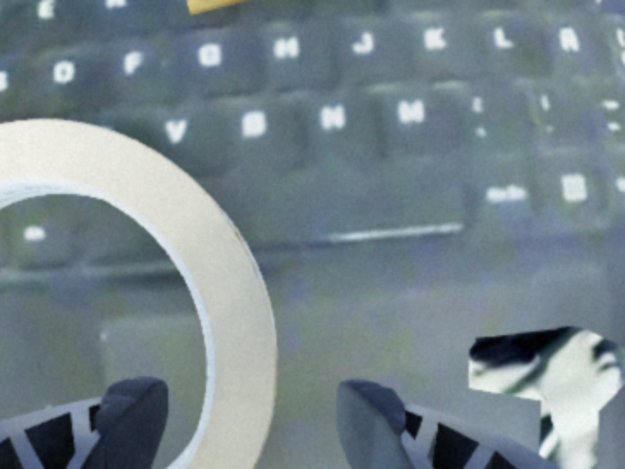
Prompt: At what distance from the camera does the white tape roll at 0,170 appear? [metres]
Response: ~0.126 metres

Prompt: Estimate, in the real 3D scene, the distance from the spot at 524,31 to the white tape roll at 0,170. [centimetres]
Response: ~13.2 centimetres

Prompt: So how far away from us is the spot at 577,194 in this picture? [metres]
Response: ~0.153 metres

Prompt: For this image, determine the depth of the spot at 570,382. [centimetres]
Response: ~14.3 centimetres

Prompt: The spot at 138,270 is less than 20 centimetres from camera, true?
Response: yep

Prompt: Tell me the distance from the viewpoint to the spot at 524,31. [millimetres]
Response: ~154 millimetres

